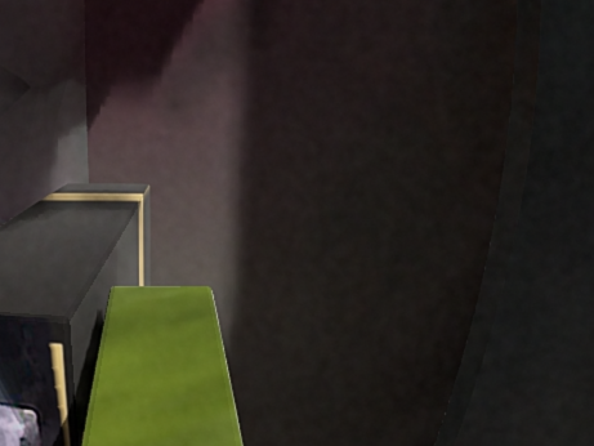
the surface at (496, 224) observed depth (m) = 0.557
the surface at (116, 380) distance from viewpoint (m) = 0.123
the surface at (496, 224) to the surface at (103, 410) straight line (m) = 0.520
the surface at (14, 365) z-depth (m) = 0.136
further back: the surface at (561, 30) or the surface at (237, 442) = surface at (561, 30)
